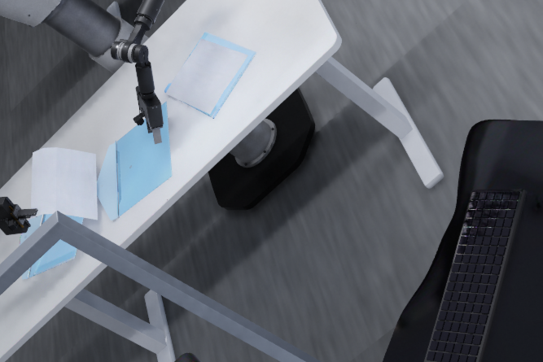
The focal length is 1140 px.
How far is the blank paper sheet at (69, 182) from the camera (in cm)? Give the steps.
Physical size ≈ 20.5 cm
Opposite edges: (31, 182), (96, 183)
Apparent size = √((96 - 31)² + (183 - 182)²) = 65 px
Distance from the camera = focal length · physical size / apparent size = 1140 · 20.5 / 65 = 359.5 cm
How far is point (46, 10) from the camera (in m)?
3.811
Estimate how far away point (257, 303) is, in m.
4.063
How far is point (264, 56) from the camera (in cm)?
337.6
